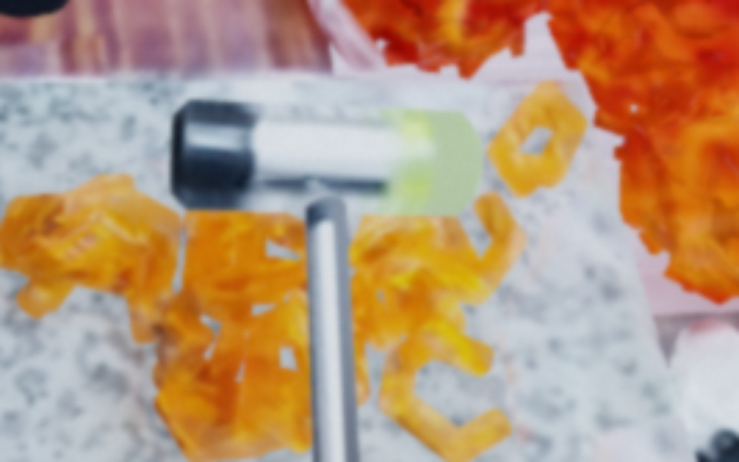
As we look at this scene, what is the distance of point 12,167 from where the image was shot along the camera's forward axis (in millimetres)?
263

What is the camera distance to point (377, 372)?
271 millimetres

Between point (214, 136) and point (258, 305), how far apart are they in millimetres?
91

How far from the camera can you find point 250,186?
7.57 inches

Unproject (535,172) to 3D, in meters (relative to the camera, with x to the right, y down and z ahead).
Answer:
(0.053, -0.019, 0.302)

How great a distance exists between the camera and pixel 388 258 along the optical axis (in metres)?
0.271

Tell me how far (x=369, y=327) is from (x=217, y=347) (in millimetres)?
45

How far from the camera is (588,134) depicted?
326mm

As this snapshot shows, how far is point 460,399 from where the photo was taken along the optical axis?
0.902 ft

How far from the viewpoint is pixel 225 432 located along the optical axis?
24.3 centimetres

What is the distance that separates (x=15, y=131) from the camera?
0.877 feet

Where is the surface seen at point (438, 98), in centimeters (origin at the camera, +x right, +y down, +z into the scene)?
(2.3, -4.6, 31.5)

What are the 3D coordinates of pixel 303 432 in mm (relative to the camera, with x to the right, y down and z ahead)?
(-19, 54, 244)

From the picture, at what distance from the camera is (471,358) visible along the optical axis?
271mm
